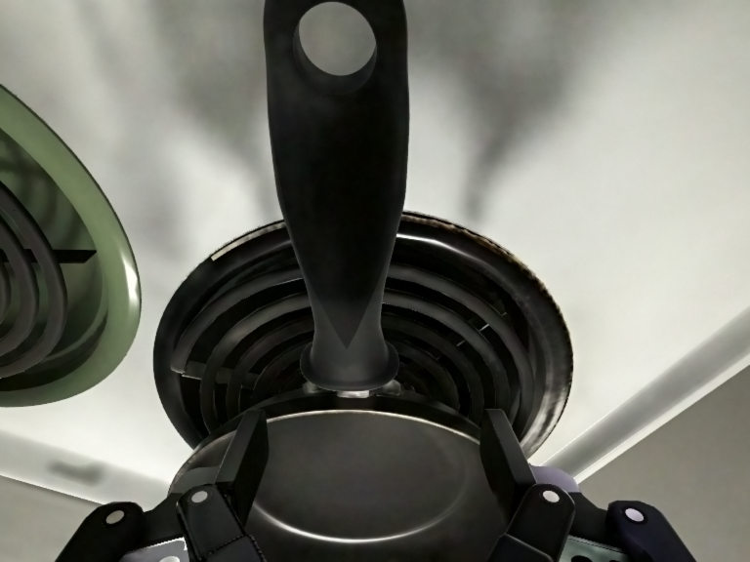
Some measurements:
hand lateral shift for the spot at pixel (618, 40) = right by 88 mm
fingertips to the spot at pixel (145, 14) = left by 81 mm, then up by 143 mm, then forward by 32 mm
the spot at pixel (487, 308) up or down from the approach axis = up
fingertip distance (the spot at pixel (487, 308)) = 75 mm
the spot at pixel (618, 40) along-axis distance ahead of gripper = 34 mm
